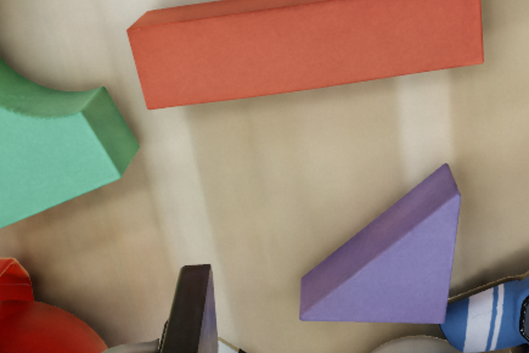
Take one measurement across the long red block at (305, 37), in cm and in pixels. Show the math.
Real size ≈ 14.8 cm
Edges: (135, 63), (481, 12)
Size in the image = √((481 − 135)² + (63 − 12)²) = 350 px
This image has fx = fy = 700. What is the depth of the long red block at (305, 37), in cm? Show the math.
Depth = focal length × real size / size in the image = 700 × 14.8 / 350 = 29.6 cm
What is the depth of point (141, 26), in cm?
29.7
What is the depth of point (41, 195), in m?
0.326
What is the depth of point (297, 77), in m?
0.304
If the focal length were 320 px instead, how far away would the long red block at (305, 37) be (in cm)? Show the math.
Depth = focal length × real size / size in the image = 320 × 14.8 / 350 = 13.5 cm
